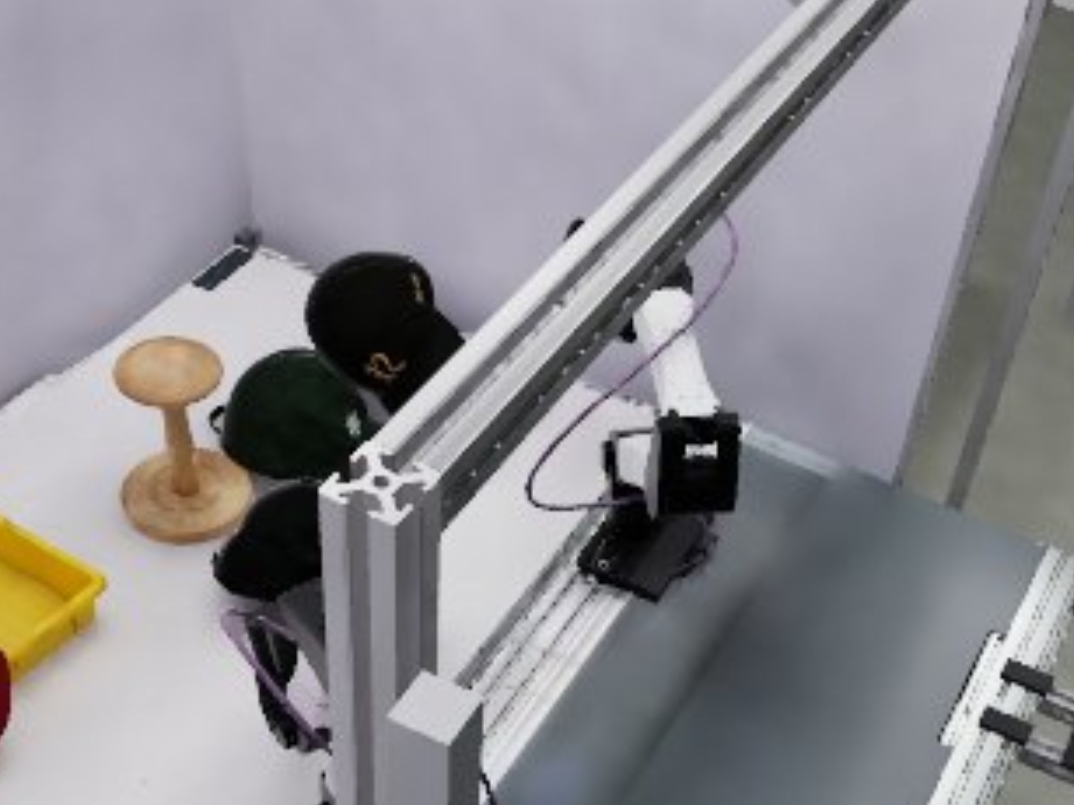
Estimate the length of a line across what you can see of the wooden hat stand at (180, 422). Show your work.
Physical size ~ 25.4 cm
Endpoints: (176, 336), (188, 545)
Apparent size = sqrt((188 - 176)**2 + (545 - 336)**2) = 209 px
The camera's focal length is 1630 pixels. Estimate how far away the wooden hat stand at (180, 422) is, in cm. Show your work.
Depth = focal length * physical size / apparent size = 1630 * 25.4 / 209 = 198.1 cm
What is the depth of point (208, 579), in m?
1.966
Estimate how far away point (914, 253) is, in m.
2.018
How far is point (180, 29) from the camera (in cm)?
210.3
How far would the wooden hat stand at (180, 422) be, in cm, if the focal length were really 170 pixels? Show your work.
Depth = focal length * physical size / apparent size = 170 * 25.4 / 209 = 20.7 cm
